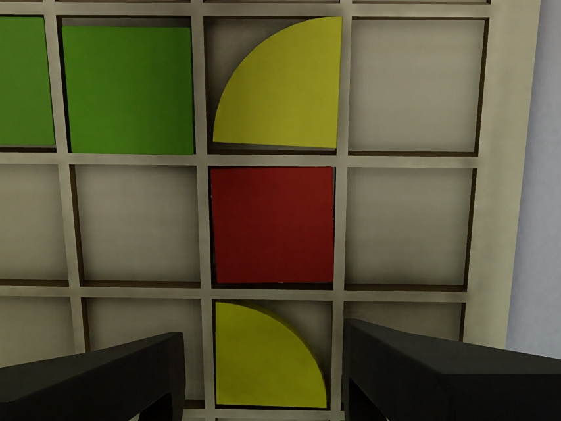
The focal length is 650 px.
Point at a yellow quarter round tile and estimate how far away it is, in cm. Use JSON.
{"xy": [256, 375], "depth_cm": 14.4}
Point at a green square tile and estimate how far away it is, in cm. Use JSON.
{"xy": [151, 78], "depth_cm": 12.7}
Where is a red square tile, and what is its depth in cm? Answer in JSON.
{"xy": [274, 236], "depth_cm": 13.5}
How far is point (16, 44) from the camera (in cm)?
12.6
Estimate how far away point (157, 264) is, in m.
0.140
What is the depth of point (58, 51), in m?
0.126
